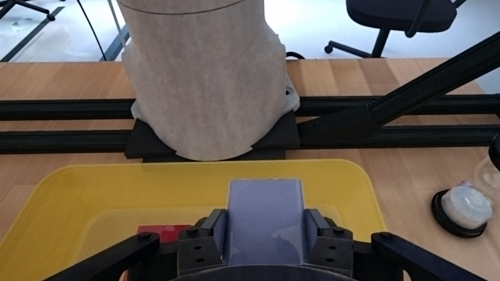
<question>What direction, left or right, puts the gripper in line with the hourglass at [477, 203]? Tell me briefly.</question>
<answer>Right, as far as I can tell.</answer>
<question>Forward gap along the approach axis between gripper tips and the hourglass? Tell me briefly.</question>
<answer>65 mm along the approach axis.</answer>
